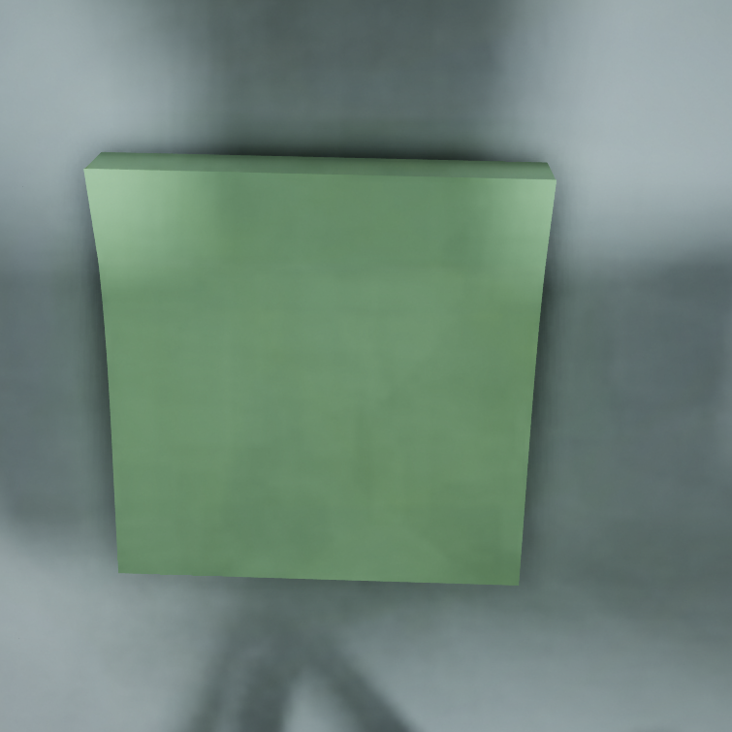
**Question:** Camera-to-spot at pixel [505, 570] range (centimeters)?
**Answer:** 16.2 cm.

**Question:** From where the camera sits, does the spot at pixel [307, 184] lie nearer than the spot at pixel [569, 469]? Return a boolean.
**Answer:** True

**Question:** Could you estimate how far the spot at pixel [197, 313] is from the camera (centimeters)?
**Answer:** 15.0 cm.

